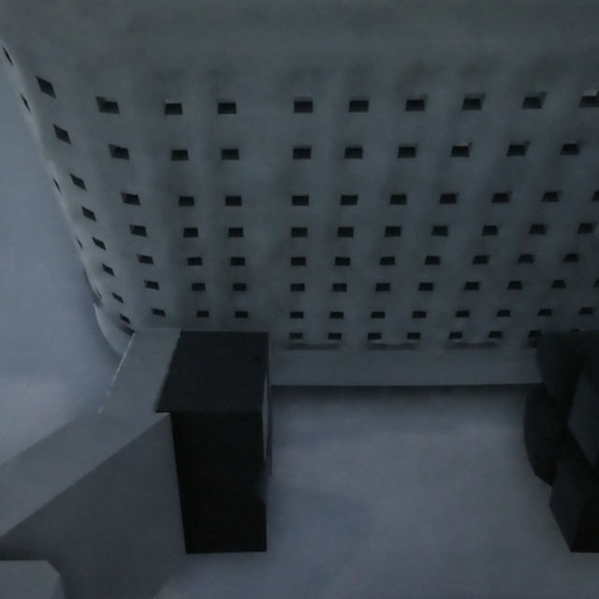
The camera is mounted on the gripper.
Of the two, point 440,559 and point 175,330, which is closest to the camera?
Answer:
Point 175,330
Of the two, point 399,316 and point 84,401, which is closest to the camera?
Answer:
Point 399,316
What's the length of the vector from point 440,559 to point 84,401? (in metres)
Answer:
Approx. 0.058 metres
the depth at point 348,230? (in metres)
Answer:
Approx. 0.067 metres
